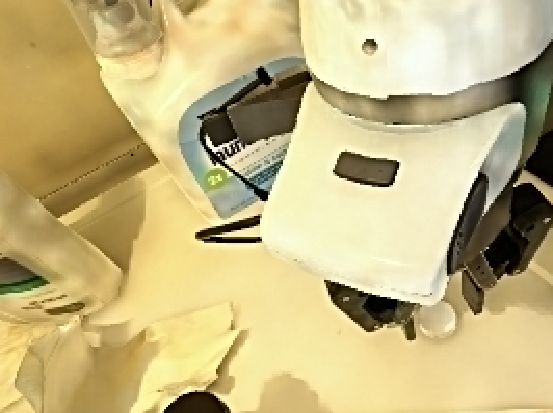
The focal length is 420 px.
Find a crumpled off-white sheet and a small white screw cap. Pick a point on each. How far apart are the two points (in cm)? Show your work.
Crumpled off-white sheet: pixel (154, 374), depth ≈ 40.1 cm
Small white screw cap: pixel (429, 322), depth ≈ 36.6 cm
Difference in the image plane ≈ 26.1 cm
Depth difference = 40.1 − 36.6 = 3.5 cm
Total distance = √(difference in the image plane² + depth difference²) = √(26.1² + 3.5²) = 26.3 cm
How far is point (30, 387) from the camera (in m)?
0.298
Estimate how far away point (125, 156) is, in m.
0.698
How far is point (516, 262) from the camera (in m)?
0.266
